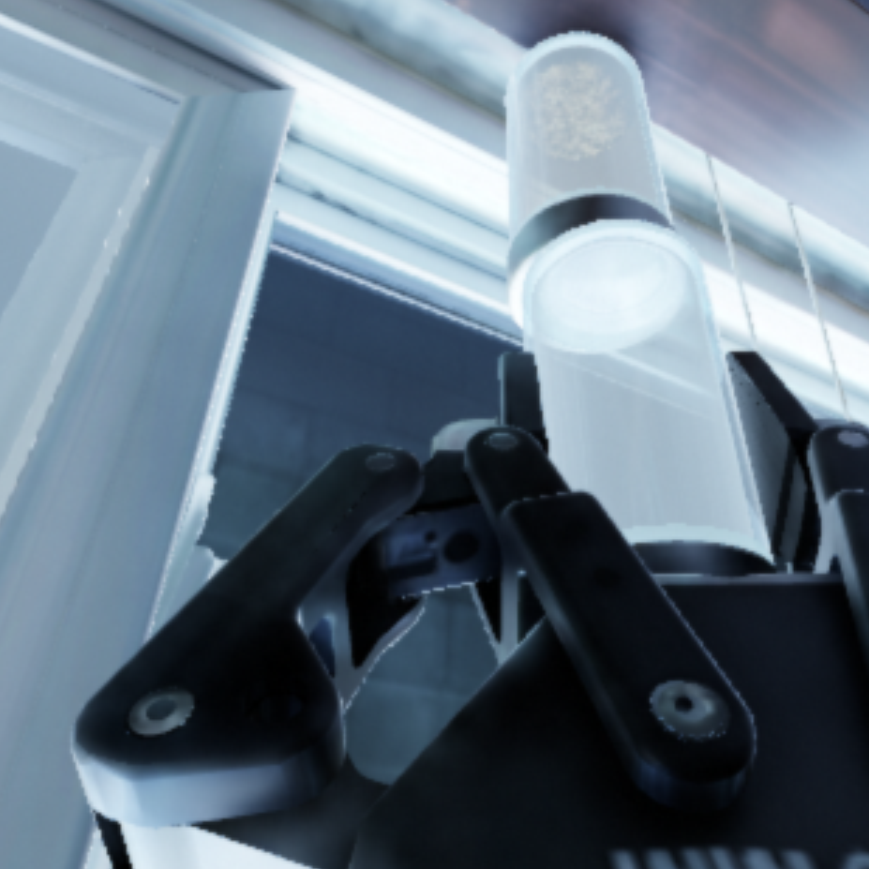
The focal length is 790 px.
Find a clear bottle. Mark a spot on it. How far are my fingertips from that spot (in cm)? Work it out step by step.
Where the fingertips would meet: pixel (625, 391), depth ≈ 17.0 cm
Clear bottle: pixel (572, 122), depth ≈ 20.5 cm
Forward = object depth - fingertip depth = 20.5 - 17.0 = 3.5 cm
Right of the fingertips ≈ -0.8 cm
Down from the fingertips ≈ -6.9 cm
Straight-line distance = √(forward² + right² + down²) = √(3.5² + (-0.8)² + (-6.9)²) = 7.8 cm
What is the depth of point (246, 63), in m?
0.28
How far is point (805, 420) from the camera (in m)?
0.14
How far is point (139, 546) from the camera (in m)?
0.17
